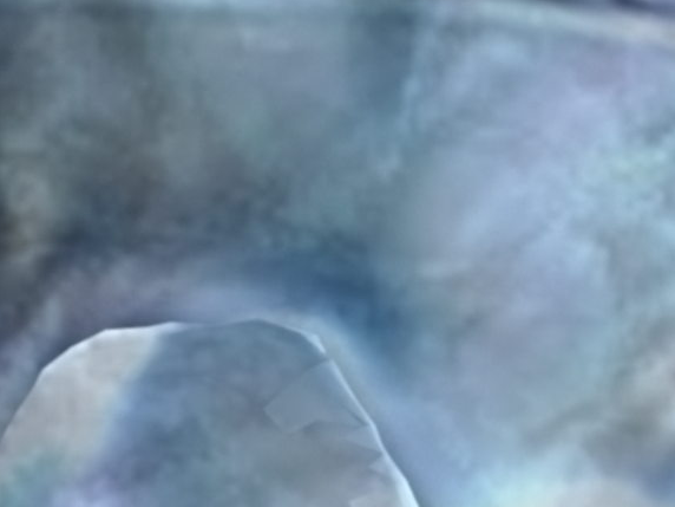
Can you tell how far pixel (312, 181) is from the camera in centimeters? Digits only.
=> 8.6
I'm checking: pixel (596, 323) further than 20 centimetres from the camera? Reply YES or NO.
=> NO
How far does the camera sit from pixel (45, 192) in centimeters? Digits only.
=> 9.2
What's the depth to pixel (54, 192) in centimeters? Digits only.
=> 9.2
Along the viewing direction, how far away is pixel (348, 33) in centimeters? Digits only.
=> 8.9
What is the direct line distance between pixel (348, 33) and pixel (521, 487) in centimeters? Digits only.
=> 4.0
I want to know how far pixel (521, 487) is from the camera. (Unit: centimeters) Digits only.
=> 8.3
